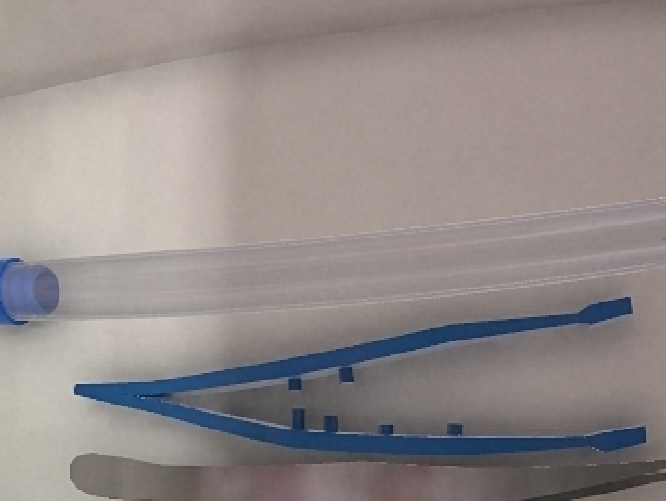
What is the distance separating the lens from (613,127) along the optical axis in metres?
0.11

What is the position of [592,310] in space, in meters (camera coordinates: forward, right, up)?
(0.099, 0.044, -0.011)

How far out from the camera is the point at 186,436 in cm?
11.8

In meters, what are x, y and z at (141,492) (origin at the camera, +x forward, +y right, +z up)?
(0.114, -0.039, -0.049)

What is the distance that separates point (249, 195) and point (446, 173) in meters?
0.04

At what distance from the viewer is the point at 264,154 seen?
0.13 meters

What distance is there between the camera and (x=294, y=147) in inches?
5.09

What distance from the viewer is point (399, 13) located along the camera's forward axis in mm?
128

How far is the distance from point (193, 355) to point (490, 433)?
0.195ft

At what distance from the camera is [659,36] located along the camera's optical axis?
0.12m

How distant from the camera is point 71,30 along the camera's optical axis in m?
0.13

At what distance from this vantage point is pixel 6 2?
123 mm

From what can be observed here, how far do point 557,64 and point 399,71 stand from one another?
0.03 metres

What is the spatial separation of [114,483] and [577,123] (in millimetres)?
120
